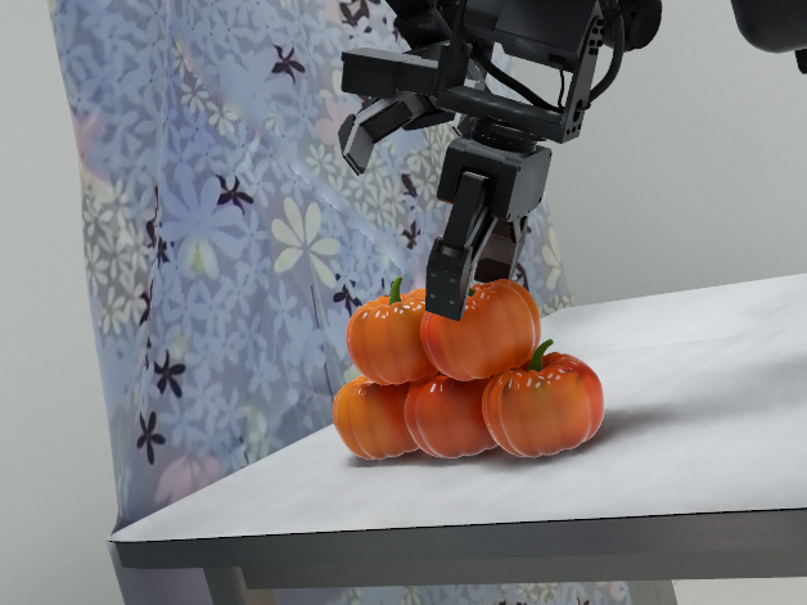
I'm curious how wide the orange pumpkin at <522, 416> is. In metres, please.

Close to 0.085 m.

What distance is the orange pumpkin at <522, 416> from the camera at? In metres, please.

That's 1.113 m.

